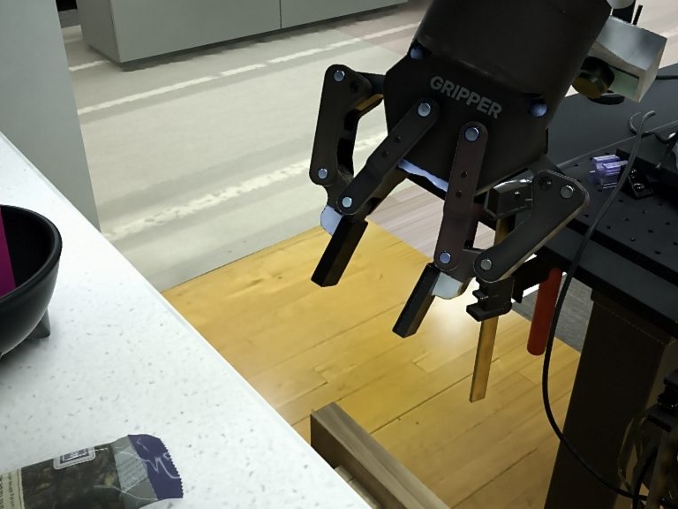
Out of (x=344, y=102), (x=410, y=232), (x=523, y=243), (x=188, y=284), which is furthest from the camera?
(x=410, y=232)

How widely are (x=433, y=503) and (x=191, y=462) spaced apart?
0.439 ft

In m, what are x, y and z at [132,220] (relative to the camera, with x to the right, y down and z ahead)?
(-0.616, -0.102, 2.251)

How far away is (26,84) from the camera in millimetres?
1594

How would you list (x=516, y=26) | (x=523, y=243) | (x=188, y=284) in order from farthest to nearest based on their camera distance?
(x=188, y=284)
(x=523, y=243)
(x=516, y=26)

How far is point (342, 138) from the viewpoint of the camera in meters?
0.376

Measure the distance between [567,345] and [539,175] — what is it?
5.041 ft

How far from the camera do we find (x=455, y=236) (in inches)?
13.52

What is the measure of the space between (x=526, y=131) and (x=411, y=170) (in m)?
0.055

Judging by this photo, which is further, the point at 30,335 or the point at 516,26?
the point at 30,335

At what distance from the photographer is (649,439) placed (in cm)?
64.5

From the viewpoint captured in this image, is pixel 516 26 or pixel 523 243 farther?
pixel 523 243

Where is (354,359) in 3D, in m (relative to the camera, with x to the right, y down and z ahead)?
(0.036, 0.241, 1.731)

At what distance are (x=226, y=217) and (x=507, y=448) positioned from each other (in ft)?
3.718

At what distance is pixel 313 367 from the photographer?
1.707 meters

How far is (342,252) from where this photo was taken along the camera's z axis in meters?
0.374

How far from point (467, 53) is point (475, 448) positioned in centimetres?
129.8

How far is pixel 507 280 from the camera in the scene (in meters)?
0.720

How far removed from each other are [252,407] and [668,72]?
0.911m

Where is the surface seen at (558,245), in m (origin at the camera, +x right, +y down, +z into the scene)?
(0.197, -0.008, 0.676)

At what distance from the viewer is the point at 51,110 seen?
65.01 inches

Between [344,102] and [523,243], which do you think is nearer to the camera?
[523,243]

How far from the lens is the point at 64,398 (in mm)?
408
